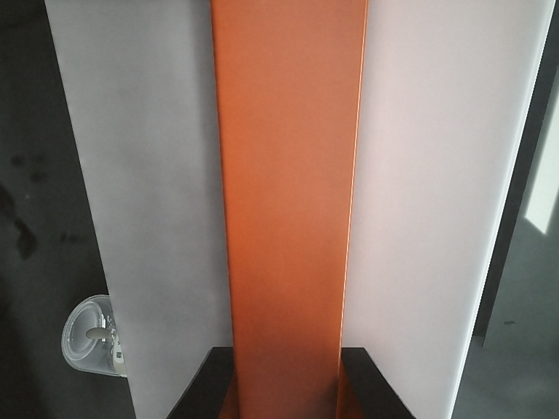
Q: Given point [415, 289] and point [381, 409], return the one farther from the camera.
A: Out of point [415, 289] and point [381, 409], the one further from the camera is point [415, 289].
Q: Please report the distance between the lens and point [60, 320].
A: The range from the camera to point [60, 320] is 14.9 in.
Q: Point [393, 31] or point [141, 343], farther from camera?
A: Of point [393, 31] and point [141, 343], the more distant from the viewpoint is point [141, 343].
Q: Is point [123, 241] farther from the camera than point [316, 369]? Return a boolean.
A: True
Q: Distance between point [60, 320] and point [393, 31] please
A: As the crow flies, point [60, 320] to point [393, 31] is 16.6 in.
